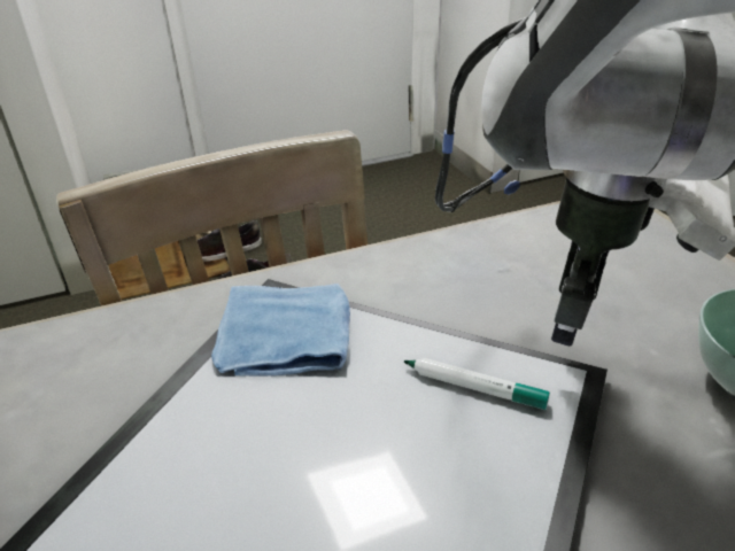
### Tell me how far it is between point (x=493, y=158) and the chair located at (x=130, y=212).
1938mm.

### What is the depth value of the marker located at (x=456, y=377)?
645mm.

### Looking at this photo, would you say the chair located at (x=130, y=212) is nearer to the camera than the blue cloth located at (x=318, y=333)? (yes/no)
No.

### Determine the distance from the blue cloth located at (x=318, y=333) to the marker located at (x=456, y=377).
161mm.

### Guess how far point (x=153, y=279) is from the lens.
865mm.

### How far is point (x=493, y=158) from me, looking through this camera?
2531mm.

